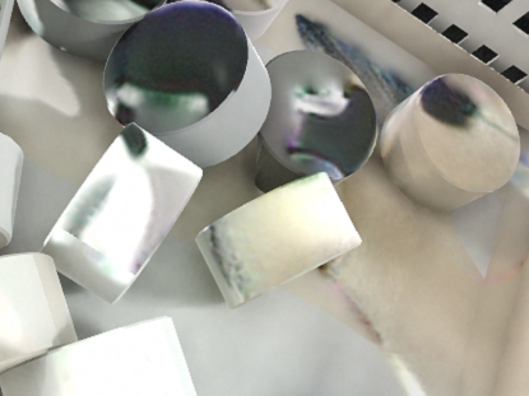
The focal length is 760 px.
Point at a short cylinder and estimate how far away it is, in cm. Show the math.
Pixel: (194, 64)
Opposite edges: (120, 38), (266, 117)
Size in pixels = √((266 − 120)² + (117 − 38)²) = 166 px
Actual size ≈ 6.0 cm
Distance = focal length × actual size / size in pixels = 760 × 6.0 / 166 = 27.5 cm
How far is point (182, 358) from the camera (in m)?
0.23
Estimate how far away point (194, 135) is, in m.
0.26
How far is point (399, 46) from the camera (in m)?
0.35
